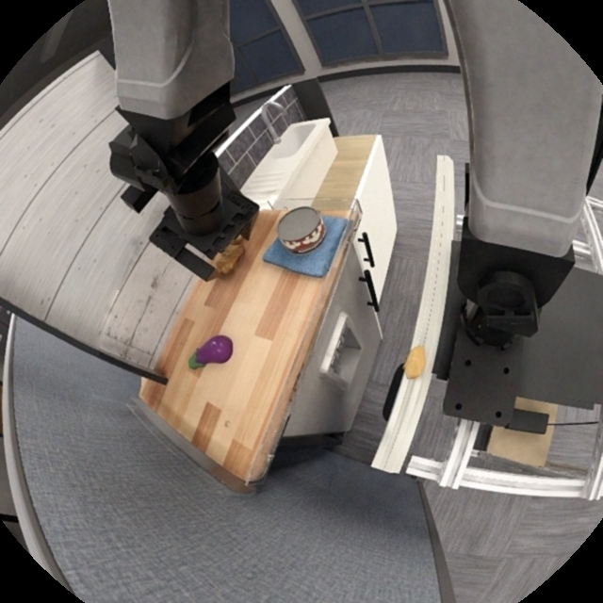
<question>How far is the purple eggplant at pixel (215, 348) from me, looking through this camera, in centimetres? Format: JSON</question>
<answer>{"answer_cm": 32.2}</answer>
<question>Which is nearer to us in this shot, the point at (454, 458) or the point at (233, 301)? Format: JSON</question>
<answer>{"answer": "point at (454, 458)"}</answer>
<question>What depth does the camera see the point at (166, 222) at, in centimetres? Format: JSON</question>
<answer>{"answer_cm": 28.1}</answer>
